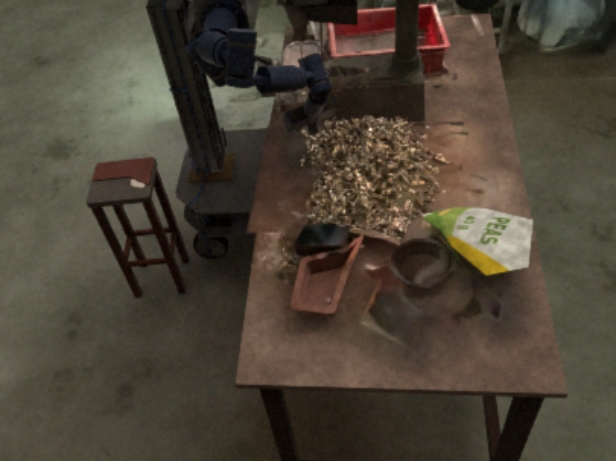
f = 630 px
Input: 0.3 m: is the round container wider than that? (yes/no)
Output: no
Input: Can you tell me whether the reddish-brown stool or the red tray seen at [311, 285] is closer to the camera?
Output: red tray
